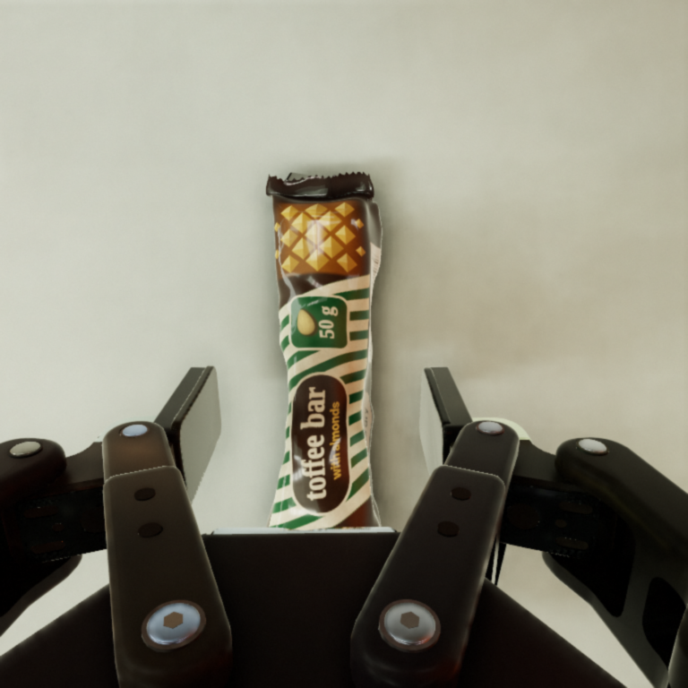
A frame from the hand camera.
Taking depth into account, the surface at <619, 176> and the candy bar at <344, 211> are 9.7 centimetres apart.
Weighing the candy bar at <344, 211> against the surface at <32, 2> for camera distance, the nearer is the candy bar at <344, 211>.
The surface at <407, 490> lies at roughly 17.9 centimetres from the camera.
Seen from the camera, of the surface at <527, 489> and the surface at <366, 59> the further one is the surface at <366, 59>.
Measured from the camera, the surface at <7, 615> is 9.8 centimetres away.
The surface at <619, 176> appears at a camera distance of 18.8 centimetres.
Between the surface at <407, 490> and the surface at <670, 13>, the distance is 18.6 centimetres.
